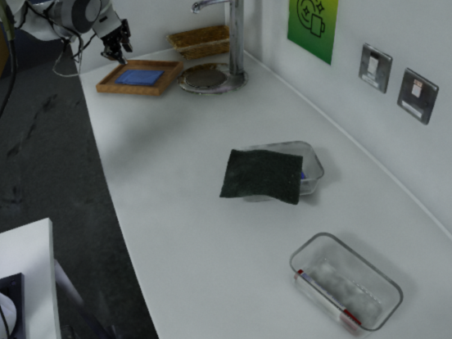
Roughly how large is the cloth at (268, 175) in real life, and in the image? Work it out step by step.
Actual size ≈ 14.2 cm
Edges: (225, 171), (301, 179)
Size in the image = √((301 − 225)² + (179 − 171)²) = 76 px
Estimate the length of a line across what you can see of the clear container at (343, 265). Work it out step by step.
Actual size ≈ 10.5 cm
Edges: (321, 309), (364, 258)
Size in the image = √((364 − 321)² + (309 − 258)²) = 67 px
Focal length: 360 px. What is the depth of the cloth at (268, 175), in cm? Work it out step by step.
Distance from the camera = focal length × actual size / size in the image = 360 × 14.2 / 76 = 67.3 cm
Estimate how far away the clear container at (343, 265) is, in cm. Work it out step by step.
Distance from the camera = focal length × actual size / size in the image = 360 × 10.5 / 67 = 56.4 cm
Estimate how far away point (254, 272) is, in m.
0.596
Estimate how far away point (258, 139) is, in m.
0.836
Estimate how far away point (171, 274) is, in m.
0.595
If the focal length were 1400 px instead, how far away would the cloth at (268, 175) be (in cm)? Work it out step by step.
Distance from the camera = focal length × actual size / size in the image = 1400 × 14.2 / 76 = 261.6 cm
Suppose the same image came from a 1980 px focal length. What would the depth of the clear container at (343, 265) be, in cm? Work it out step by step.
Distance from the camera = focal length × actual size / size in the image = 1980 × 10.5 / 67 = 310.3 cm
